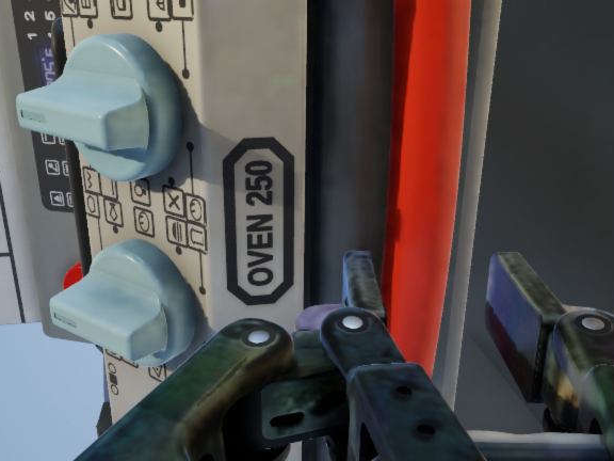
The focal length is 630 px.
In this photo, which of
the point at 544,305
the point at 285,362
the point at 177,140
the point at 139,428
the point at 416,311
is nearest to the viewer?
the point at 139,428

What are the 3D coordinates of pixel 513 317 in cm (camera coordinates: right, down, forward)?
(4.7, 2.0, 14.9)

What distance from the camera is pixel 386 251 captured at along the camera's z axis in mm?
196

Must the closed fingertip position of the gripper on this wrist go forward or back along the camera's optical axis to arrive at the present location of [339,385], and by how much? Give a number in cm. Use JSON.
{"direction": "back", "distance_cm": 5.1}

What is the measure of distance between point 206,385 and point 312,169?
0.406 ft

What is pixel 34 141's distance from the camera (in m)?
0.390

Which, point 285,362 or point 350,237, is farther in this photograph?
point 350,237

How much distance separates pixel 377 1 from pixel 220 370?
0.126 m

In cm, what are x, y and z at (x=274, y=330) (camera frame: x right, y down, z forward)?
(-0.6, 1.9, 11.9)

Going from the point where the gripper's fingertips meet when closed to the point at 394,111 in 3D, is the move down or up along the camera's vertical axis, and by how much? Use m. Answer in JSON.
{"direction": "up", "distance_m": 0.048}

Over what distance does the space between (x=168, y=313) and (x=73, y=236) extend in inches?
10.19

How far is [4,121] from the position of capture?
0.405 m

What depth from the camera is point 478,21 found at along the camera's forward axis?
0.639ft

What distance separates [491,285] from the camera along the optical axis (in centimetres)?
16.5

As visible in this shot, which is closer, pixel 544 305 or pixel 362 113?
pixel 544 305

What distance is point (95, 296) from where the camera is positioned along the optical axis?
18.8 cm

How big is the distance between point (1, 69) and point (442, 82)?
31.1cm

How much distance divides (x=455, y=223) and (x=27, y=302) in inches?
13.89

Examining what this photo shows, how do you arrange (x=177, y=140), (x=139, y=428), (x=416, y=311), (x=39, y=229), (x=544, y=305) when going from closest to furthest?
1. (x=139, y=428)
2. (x=544, y=305)
3. (x=177, y=140)
4. (x=416, y=311)
5. (x=39, y=229)

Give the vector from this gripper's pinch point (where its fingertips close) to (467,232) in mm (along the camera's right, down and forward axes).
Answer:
(24, -14, 51)

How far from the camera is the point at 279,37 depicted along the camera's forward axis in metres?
0.157

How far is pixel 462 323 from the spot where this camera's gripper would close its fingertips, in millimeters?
72

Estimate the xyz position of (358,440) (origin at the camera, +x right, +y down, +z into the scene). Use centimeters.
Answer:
(0.8, 3.3, 10.0)

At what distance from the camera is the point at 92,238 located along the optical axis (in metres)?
0.207

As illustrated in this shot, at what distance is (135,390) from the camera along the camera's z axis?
0.719ft

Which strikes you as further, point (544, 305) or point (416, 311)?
point (416, 311)

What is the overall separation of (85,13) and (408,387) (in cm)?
14.0
